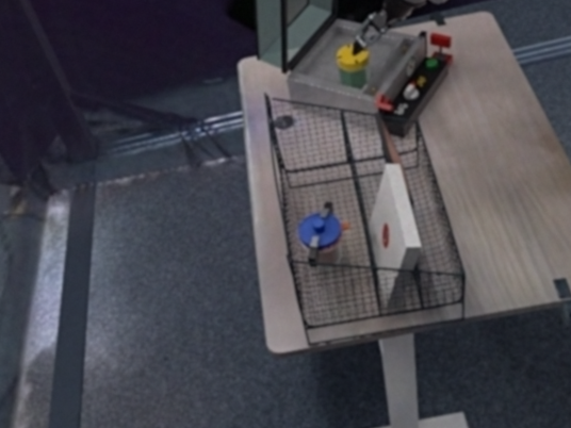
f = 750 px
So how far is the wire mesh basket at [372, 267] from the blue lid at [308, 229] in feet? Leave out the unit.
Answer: 0.6
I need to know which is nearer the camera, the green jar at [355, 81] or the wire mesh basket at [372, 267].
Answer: wire mesh basket
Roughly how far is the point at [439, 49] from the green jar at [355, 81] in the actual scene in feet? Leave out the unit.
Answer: 0.7
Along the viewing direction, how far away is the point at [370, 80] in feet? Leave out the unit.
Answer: 4.9
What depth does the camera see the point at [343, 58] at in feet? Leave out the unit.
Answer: 4.8
